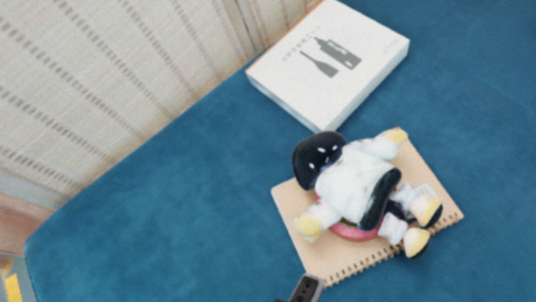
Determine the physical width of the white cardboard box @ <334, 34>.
207 millimeters
